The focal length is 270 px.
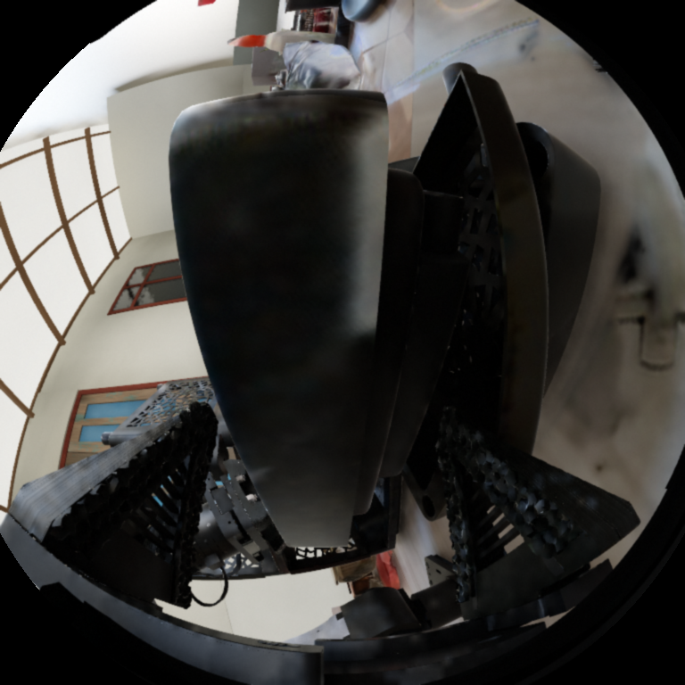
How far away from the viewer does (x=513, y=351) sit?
71 mm

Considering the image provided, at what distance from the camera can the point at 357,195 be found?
0.054m

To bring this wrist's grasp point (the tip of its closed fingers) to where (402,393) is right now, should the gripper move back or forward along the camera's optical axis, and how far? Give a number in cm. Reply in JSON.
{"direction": "forward", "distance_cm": 3.1}

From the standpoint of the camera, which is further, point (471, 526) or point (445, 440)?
point (445, 440)

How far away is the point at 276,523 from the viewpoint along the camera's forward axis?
0.146 metres

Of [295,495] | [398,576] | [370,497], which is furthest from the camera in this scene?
[398,576]

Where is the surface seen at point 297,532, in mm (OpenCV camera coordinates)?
(-32, 136, 159)

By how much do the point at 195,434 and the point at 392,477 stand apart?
37.7 centimetres

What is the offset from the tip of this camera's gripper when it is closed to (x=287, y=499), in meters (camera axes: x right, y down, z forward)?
(-0.023, 0.054, 0.027)

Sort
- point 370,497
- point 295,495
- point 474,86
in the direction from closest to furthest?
1. point 474,86
2. point 295,495
3. point 370,497

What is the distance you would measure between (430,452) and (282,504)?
172 millimetres

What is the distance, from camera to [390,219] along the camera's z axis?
8.0 centimetres

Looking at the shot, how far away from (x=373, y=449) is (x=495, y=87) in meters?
0.192

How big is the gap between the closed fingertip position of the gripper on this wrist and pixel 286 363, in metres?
0.033

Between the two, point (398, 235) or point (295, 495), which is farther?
point (295, 495)

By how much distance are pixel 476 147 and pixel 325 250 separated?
12.3cm

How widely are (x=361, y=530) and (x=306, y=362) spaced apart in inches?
22.30

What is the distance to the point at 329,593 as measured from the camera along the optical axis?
3.155 feet

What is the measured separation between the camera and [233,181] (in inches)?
1.96

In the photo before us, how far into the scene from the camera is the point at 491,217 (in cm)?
10.9

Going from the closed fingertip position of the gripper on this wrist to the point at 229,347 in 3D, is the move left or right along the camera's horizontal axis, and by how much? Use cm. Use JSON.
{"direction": "left", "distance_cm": 2.6}

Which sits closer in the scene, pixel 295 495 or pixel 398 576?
pixel 295 495

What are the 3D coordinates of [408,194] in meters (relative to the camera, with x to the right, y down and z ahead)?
(0.021, -0.047, 0.076)

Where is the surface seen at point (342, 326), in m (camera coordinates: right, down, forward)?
(0.000, -0.004, 0.072)

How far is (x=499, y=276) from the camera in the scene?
0.107 metres

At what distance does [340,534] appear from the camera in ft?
0.536

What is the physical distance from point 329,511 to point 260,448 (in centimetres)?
7.2
